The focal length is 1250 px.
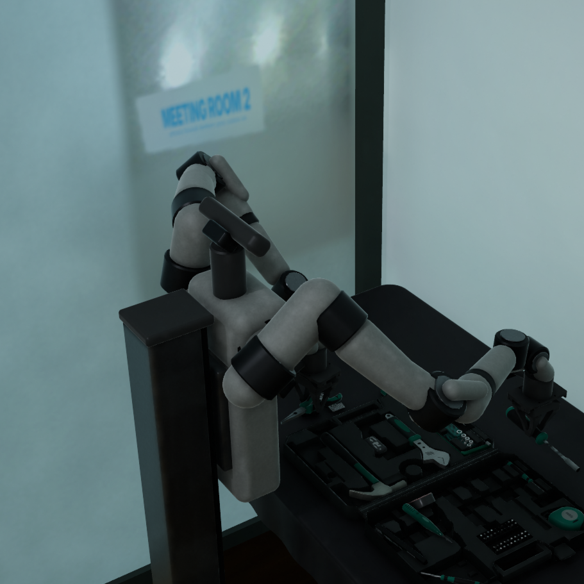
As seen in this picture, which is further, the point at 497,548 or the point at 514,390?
the point at 514,390

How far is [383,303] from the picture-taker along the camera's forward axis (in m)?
3.02

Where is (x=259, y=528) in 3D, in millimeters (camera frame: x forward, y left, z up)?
(3400, 87, -645)

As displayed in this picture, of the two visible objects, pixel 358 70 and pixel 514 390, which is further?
pixel 358 70

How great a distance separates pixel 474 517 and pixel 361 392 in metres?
0.47

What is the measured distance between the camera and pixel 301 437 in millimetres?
2533

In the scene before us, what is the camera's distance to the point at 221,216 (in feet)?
6.85

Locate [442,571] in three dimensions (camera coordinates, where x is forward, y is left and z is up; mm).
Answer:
(2233, -269, -501)

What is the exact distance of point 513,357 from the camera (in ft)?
7.43

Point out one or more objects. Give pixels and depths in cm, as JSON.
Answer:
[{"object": "green tape measure", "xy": [565, 517], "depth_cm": 229.5}, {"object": "adjustable wrench", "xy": [443, 457], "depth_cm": 246.5}]

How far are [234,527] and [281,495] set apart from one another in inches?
38.42

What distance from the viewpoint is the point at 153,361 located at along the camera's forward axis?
205.9 cm

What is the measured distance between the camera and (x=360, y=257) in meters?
3.16

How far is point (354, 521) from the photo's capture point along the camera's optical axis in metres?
2.36

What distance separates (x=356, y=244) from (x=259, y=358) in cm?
117.6

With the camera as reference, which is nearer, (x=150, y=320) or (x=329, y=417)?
(x=150, y=320)

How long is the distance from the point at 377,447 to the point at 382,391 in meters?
0.21

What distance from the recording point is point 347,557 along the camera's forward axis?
2.28m
